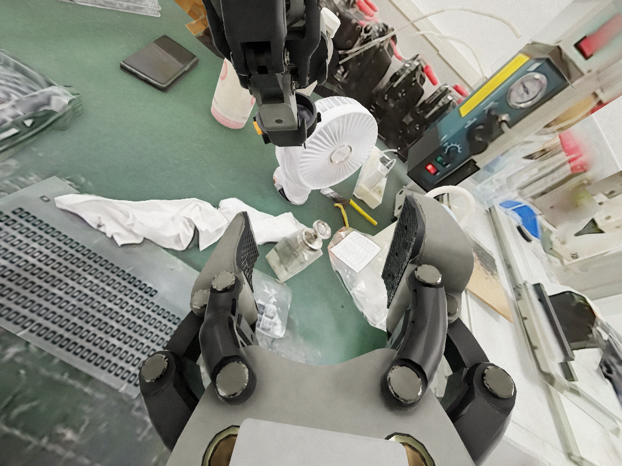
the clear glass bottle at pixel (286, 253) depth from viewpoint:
0.337 metres
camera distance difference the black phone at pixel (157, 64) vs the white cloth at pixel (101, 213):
0.173 metres
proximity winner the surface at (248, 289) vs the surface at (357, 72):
the surface at (248, 289)
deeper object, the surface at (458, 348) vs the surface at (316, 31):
the surface at (316, 31)
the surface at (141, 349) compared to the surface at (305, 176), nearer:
the surface at (141, 349)
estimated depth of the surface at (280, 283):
0.368 metres
